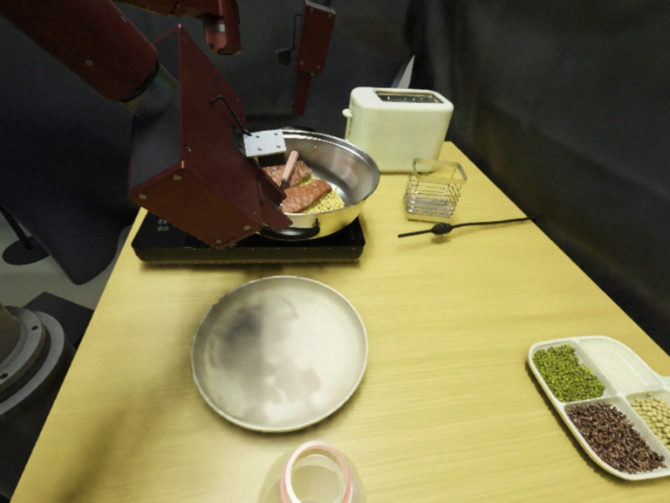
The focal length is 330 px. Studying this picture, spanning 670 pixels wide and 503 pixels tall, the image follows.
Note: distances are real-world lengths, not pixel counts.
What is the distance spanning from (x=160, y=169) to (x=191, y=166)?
0.74 inches

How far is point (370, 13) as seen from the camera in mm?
1014

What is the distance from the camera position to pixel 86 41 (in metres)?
0.18

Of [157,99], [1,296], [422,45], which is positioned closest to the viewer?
[157,99]

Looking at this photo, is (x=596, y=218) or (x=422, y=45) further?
(x=422, y=45)

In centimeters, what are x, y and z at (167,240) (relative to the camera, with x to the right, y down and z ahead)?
(-24.7, -1.6, 48.5)

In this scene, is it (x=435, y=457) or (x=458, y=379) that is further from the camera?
(x=458, y=379)

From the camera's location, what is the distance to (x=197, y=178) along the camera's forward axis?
19.9 centimetres

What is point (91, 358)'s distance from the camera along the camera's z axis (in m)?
0.39

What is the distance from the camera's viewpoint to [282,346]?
1.395 feet

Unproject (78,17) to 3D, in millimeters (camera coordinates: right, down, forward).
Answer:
(-132, -120, 169)

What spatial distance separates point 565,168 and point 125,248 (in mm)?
791

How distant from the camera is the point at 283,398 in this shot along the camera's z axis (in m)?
0.38

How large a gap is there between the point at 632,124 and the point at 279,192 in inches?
21.31

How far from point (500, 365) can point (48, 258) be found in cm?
183.0

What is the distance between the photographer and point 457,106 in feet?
3.28

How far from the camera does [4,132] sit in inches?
42.28
